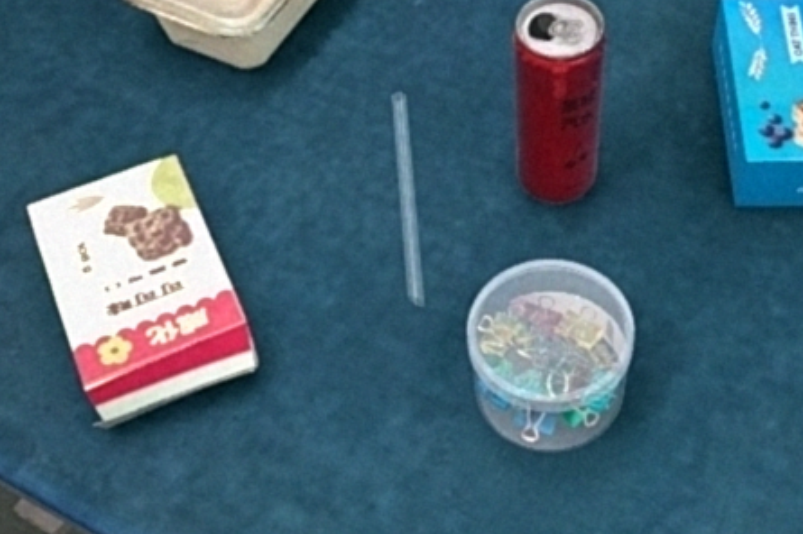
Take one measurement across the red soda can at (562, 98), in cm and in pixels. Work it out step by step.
True size ≈ 5.5 cm
Edges: (514, 98), (600, 98)
Apparent size = 600 − 514 = 86 px
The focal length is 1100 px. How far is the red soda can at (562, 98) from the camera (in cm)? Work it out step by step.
Depth = focal length × true size / apparent size = 1100 × 5.5 / 86 = 70.3 cm
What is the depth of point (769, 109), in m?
0.759
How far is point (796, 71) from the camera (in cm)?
77.7
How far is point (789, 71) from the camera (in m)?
0.777
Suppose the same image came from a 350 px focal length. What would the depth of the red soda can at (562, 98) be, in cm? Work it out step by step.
Depth = focal length × true size / apparent size = 350 × 5.5 / 86 = 22.4 cm
